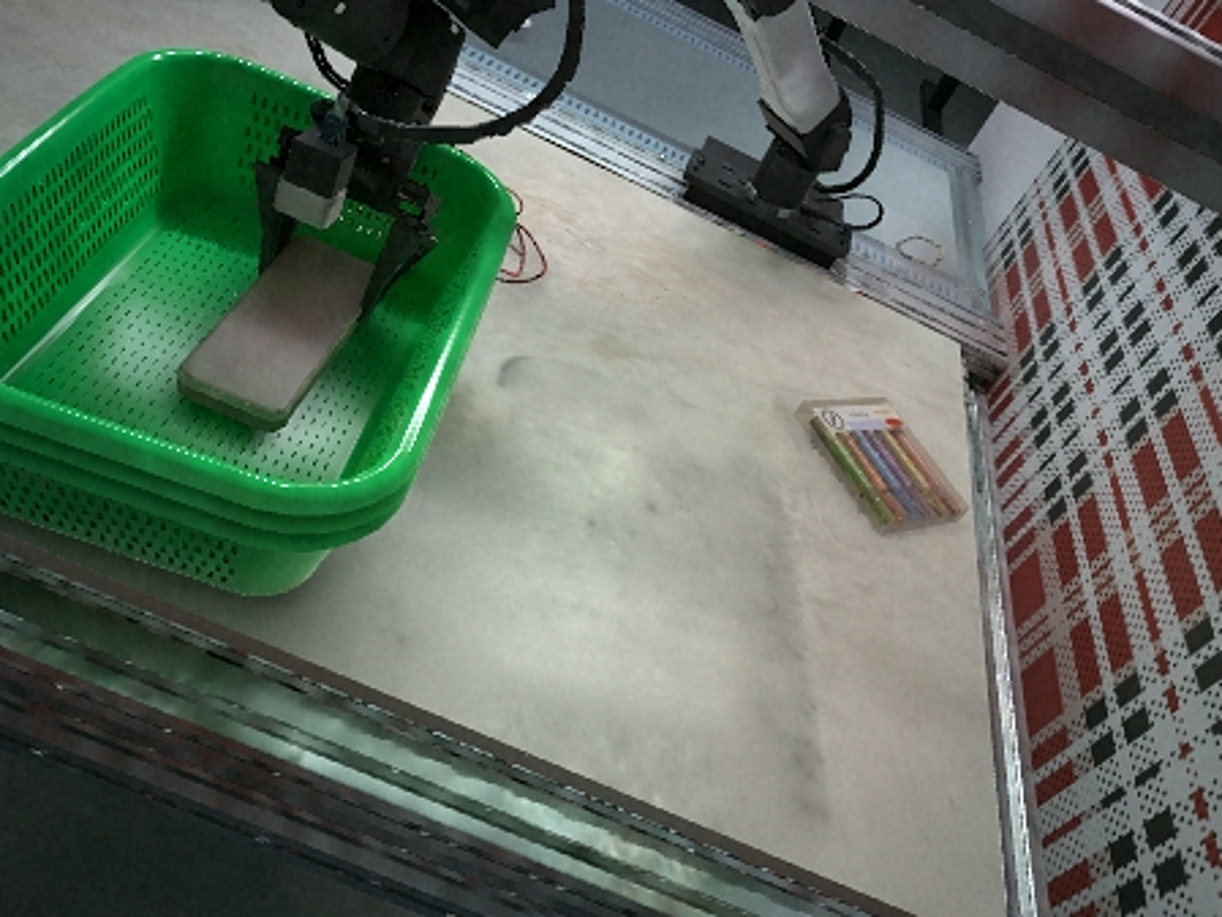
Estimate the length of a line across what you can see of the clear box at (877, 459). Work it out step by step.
True size ≈ 14.0 cm
Edges: (833, 400), (929, 527)
Apparent size = √((929 − 833)² + (527 − 400)²) = 159 px
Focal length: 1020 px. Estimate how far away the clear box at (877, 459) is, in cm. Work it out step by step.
Depth = focal length × true size / apparent size = 1020 × 14.0 / 159 = 89.8 cm
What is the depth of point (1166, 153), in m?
0.261
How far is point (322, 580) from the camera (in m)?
0.601
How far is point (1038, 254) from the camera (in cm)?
120.0
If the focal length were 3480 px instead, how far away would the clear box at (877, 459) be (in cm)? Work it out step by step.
Depth = focal length × true size / apparent size = 3480 × 14.0 / 159 = 306.4 cm
